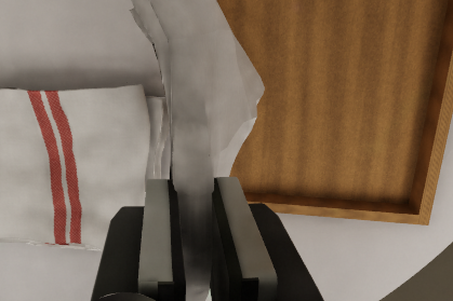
Relative to the claw's center line in the wrist camera, how far up or down is the wooden tray wall seen at [450, 58]? (in centimeters) -> up by 1.8 centimeters
Say whether the arm needs to shift left or right to align with the wooden tray wall seen at [450, 58]. -> right
How far must the end effector move forward until its tips are level with the wooden tray wall seen at [450, 58]? (in centimeters) -> approximately 16.8 centimeters
